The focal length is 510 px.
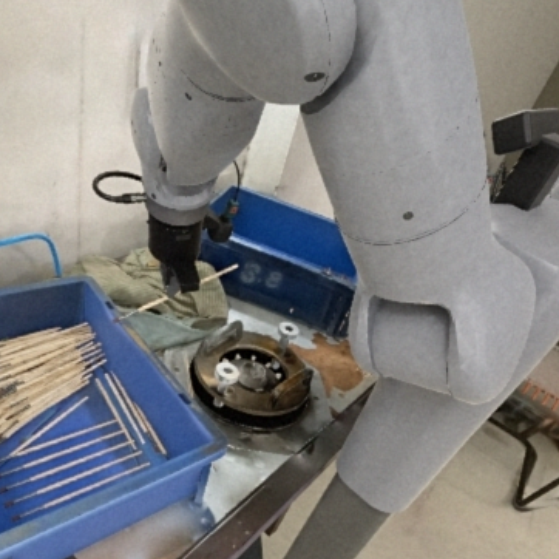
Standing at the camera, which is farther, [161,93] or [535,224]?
[535,224]

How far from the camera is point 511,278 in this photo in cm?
38.4

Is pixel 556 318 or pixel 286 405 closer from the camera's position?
pixel 556 318

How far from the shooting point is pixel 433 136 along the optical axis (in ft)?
0.911

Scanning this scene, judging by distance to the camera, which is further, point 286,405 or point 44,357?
point 286,405

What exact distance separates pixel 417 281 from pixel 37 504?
55.5cm

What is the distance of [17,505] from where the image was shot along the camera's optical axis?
583 millimetres

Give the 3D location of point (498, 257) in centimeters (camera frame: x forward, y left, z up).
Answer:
(37.5, -14.9, 1.0)

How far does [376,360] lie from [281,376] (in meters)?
0.557

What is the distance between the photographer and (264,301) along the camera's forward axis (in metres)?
1.157

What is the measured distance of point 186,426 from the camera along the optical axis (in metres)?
0.674

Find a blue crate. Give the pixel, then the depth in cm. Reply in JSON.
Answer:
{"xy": [25, 314], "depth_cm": 79.4}

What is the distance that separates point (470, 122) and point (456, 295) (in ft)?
0.368

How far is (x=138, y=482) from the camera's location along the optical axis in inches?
21.06

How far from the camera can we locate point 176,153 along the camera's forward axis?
1.485 feet

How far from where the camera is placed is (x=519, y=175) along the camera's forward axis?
0.552m

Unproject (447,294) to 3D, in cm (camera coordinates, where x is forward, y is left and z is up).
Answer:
(35.2, -10.9, -1.4)

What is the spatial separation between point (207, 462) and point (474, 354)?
0.371 m
